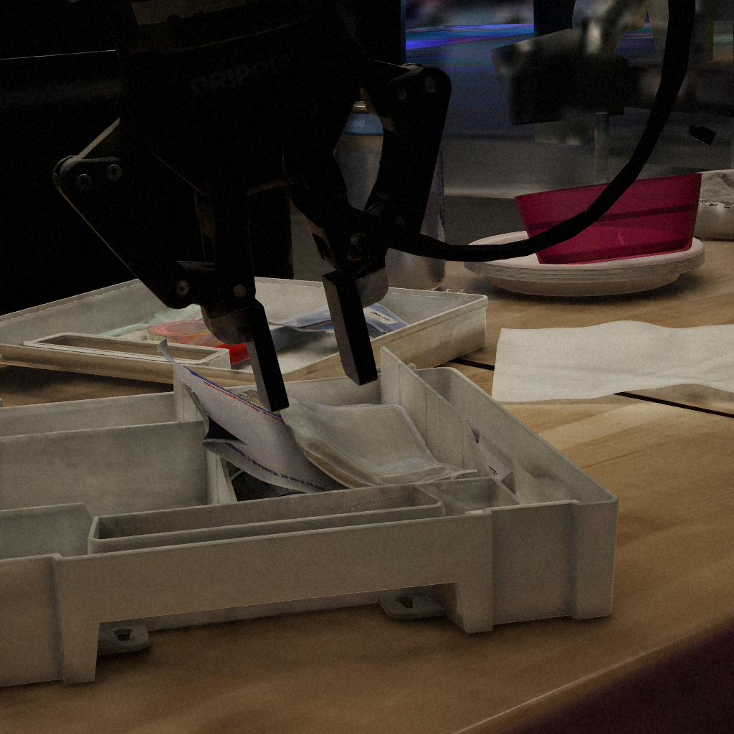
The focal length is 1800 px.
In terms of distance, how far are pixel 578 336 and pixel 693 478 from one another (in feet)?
0.908

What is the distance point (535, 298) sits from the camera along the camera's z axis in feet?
3.725

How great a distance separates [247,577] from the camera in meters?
0.562

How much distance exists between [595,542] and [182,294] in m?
0.157

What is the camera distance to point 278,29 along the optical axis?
0.579 m

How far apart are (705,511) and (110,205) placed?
0.888 feet

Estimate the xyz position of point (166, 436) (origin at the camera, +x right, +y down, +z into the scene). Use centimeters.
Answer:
(-7.3, 2.5, 65.3)

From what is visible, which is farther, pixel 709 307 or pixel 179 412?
pixel 709 307

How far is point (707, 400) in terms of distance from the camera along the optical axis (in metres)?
0.869

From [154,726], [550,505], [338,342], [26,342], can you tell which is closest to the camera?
[154,726]

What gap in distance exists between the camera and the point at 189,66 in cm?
57.5

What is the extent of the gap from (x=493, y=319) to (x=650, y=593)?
1.556ft

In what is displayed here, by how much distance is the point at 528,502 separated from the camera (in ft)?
2.207

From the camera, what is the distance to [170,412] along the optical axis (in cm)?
74.8

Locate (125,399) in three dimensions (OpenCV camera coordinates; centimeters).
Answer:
(-10.0, 1.3, 74.3)

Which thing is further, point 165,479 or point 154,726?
point 165,479

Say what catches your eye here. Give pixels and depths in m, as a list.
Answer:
- white paper sheet (539, 354): 0.971 m
- plastic packet (320, 321): 0.978 m

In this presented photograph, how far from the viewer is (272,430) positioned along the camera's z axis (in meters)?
0.667
